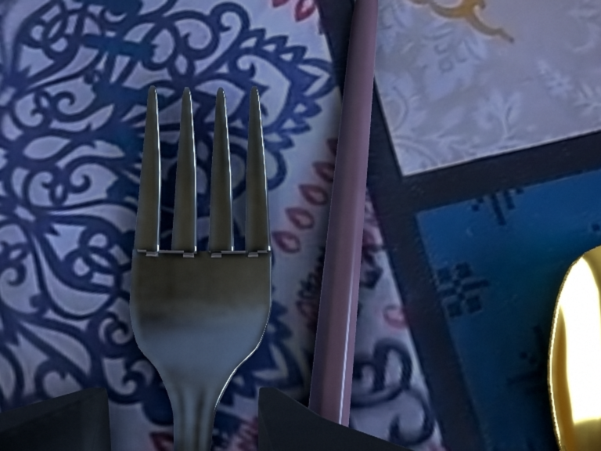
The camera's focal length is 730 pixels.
> What is the true 3D distance from the metal fork @ (213,303) to the surface at (214,214)?
16 mm
> is the metal fork @ (213,303) closer than 210 mm to the camera
yes
> Distance of the pink chopstick @ (327,348) from the lens?
126 mm
> So how far away from us is the surface at (214,214) in this picture?
135 mm
